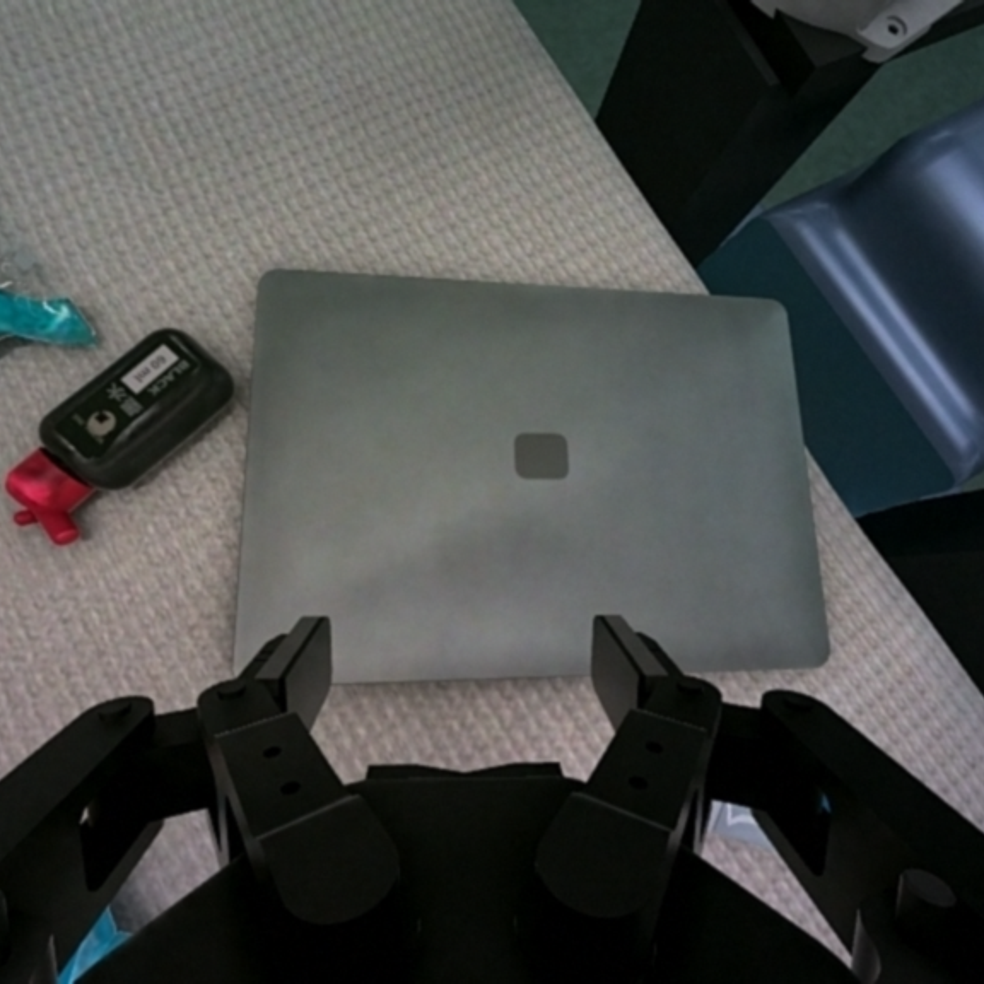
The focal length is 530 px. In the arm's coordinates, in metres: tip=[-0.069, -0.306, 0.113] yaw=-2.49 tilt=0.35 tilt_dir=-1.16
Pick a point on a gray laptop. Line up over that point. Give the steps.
Gray laptop: pixel (460, 503)
Where the gripper would land: (441, 622)
Error right in the picture ~ 0.009 m
Error up in the picture ~ 0.058 m
Picture right, in the arm's axes = (cos(yaw), sin(yaw)) = (cos(-2.49), sin(-2.49)) = (-0.795, -0.606)
Picture up, in the arm's axes = (-sin(yaw), cos(yaw)) = (0.606, -0.795)
Move = error right * picture right + error up * picture up = 0.009 * (-0.795, -0.606) + 0.058 * (0.606, -0.795) = (0.028, -0.052) m
Goal = tip + move = (-0.069, -0.306) + (0.028, -0.052) = (-0.041, -0.358) m
Length of the move = sqrt(0.028**2 + (-0.052)**2) = 0.059 m
Already lined up (within 0.02 m)? 0.059 >= 0.02, so no
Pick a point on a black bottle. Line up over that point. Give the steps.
Black bottle: pixel (127, 395)
Where the gripper would land: (441, 622)
Error right in the picture ~ -0.147 m
Error up in the picture ~ 0.104 m
Picture right, in the arm's axes = (cos(yaw), sin(yaw)) = (cos(-2.49), sin(-2.49)) = (-0.795, -0.606)
Picture up, in the arm's axes = (-sin(yaw), cos(yaw)) = (0.606, -0.795)
Move = error right * picture right + error up * picture up = -0.147 * (-0.795, -0.606) + 0.104 * (0.606, -0.795) = (0.180, 0.006) m
Goal = tip + move = (-0.069, -0.306) + (0.180, 0.006) = (0.111, -0.300) m
Length of the move = sqrt(0.180**2 + 0.006**2) = 0.180 m
Already lined up (within 0.02 m)? 0.180 >= 0.02, so no
